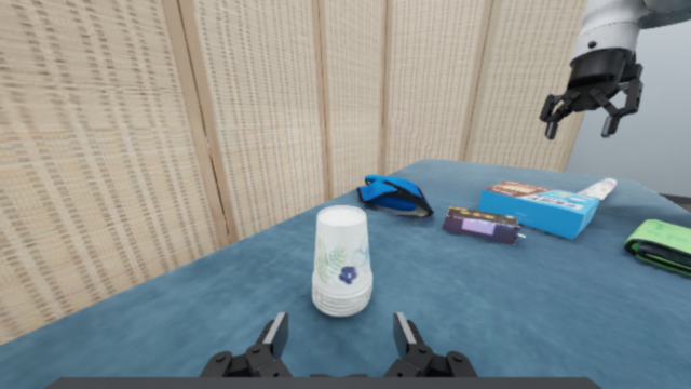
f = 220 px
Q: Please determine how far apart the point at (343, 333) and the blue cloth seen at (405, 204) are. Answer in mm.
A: 306
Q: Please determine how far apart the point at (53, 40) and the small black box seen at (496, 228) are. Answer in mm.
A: 833
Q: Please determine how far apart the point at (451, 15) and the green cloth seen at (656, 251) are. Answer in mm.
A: 1250
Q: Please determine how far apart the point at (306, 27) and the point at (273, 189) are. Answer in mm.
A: 608
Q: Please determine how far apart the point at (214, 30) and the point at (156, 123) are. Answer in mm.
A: 291
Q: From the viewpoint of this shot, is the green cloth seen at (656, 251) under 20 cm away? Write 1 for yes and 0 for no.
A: 0
